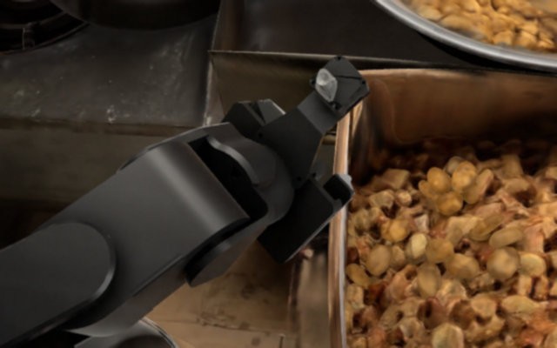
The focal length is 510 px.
[INFO] measured depth of the fried snack near 382,261: 21.5 inches
[INFO] Euclidean distance the fried snack near 382,261 to the tan oval food chunk near 413,254: 1.3 inches
[INFO] the tan oval food chunk near 413,254 or the surface at 154,177 in front: the surface at 154,177
